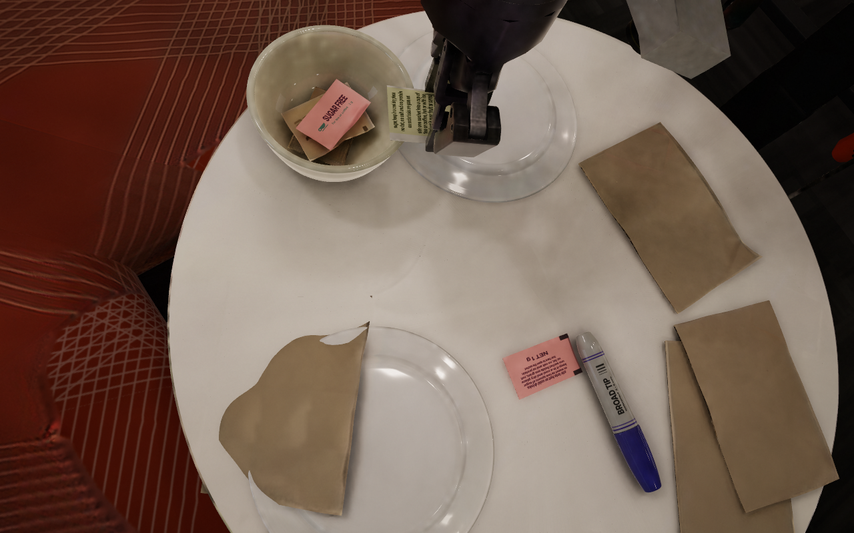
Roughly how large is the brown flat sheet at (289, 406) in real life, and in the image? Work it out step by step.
Actual span ≈ 12.1 cm
Edge pixels: (276, 502), (300, 337)
Apparent span = sqrt((300 - 276)^2 + (502 - 337)^2) = 167 px
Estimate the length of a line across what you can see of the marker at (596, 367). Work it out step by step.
Actual span ≈ 8.5 cm
Edge pixels: (581, 333), (626, 430)
Apparent span = sqrt((626 - 581)^2 + (430 - 333)^2) = 107 px
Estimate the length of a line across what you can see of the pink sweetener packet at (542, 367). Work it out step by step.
Actual span ≈ 3.5 cm
Edge pixels: (534, 345), (550, 385)
Apparent span = sqrt((550 - 534)^2 + (385 - 345)^2) = 43 px
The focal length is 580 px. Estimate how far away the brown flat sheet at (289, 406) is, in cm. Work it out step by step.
Depth = focal length * actual span / apparent span = 580 * 12.1 / 167 = 42.0 cm
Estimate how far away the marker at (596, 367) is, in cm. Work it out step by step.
Depth = focal length * actual span / apparent span = 580 * 8.5 / 107 = 46.1 cm
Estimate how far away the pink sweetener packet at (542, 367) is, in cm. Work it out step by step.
Depth = focal length * actual span / apparent span = 580 * 3.5 / 43 = 47.2 cm
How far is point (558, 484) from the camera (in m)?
0.468
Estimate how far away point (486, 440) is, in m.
0.464
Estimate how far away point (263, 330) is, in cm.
45.7
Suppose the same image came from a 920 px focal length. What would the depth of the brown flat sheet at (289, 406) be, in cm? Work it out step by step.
Depth = focal length * actual span / apparent span = 920 * 12.1 / 167 = 66.7 cm
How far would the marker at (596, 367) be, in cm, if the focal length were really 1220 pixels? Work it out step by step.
Depth = focal length * actual span / apparent span = 1220 * 8.5 / 107 = 96.9 cm
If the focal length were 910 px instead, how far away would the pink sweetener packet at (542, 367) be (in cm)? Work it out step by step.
Depth = focal length * actual span / apparent span = 910 * 3.5 / 43 = 74.1 cm
